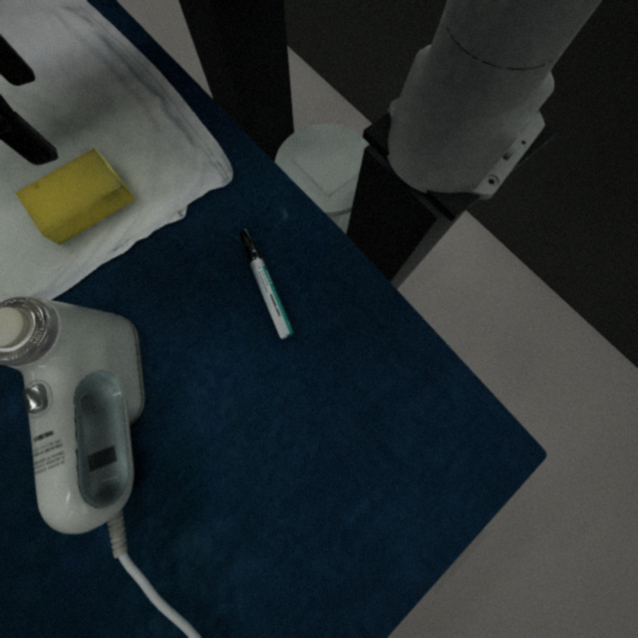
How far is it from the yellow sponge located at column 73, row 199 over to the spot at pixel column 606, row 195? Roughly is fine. Approximately 179 centimetres
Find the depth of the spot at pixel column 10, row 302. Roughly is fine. Approximately 23 centimetres
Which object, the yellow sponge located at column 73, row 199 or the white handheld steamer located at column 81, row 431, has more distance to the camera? The yellow sponge
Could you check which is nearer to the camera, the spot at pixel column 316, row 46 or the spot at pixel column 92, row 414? The spot at pixel column 92, row 414
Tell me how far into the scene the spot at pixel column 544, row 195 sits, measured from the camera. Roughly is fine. Approximately 120 centimetres
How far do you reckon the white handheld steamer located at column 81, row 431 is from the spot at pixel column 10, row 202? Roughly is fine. Approximately 33 centimetres
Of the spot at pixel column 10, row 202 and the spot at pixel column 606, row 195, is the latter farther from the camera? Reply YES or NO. YES
